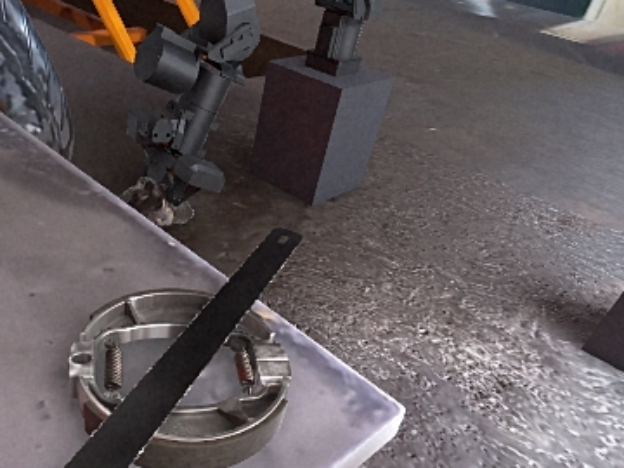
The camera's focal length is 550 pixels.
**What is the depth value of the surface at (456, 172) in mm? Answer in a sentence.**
Along the camera's viewing axis, the surface at (456, 172) is 1182 mm out.

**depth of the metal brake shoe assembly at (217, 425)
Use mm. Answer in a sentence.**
The distance from the camera to the metal brake shoe assembly at (217, 425) comes out to 248 mm.

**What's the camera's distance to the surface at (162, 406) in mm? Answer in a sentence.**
The range from the camera to the surface at (162, 406) is 237 mm.

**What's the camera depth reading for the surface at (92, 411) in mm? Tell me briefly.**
The surface at (92, 411) is at a depth of 225 mm.

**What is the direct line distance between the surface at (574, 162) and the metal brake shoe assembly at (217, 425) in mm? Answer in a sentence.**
In the real scene, the surface at (574, 162) and the metal brake shoe assembly at (217, 425) are separated by 1284 mm, point to point.

